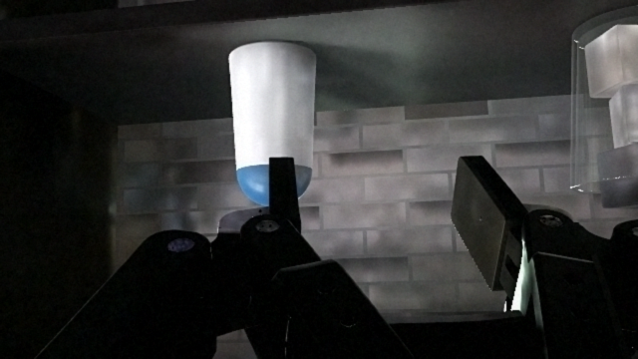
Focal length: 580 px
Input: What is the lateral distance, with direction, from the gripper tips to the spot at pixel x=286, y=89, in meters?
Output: left by 0.023
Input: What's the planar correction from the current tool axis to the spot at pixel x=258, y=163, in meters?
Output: left by 0.034, down by 0.010
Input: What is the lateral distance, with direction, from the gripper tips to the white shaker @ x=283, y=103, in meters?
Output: left by 0.025
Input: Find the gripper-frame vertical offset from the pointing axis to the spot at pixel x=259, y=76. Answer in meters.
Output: up by 0.018
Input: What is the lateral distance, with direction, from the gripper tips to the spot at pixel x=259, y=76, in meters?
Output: left by 0.033
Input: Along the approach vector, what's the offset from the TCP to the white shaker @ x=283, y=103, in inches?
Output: 2.1
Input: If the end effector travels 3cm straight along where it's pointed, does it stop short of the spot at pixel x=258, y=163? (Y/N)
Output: Y
